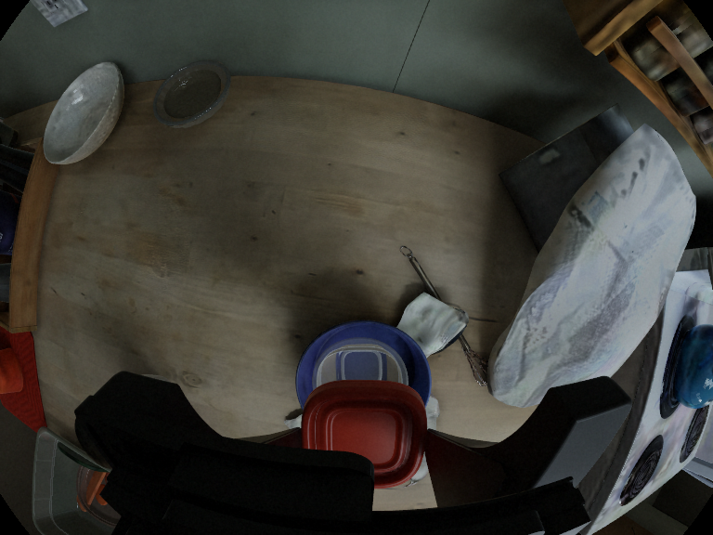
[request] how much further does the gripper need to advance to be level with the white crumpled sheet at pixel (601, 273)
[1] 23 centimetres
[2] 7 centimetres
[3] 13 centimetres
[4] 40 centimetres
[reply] 2
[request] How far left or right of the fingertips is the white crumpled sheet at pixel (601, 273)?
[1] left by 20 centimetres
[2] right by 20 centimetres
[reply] 2
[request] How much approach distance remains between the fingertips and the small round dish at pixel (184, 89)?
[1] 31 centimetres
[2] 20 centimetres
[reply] 2
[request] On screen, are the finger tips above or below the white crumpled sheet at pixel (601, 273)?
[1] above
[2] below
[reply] 2
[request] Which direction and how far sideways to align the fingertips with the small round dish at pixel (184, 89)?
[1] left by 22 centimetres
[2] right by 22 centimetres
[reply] 1
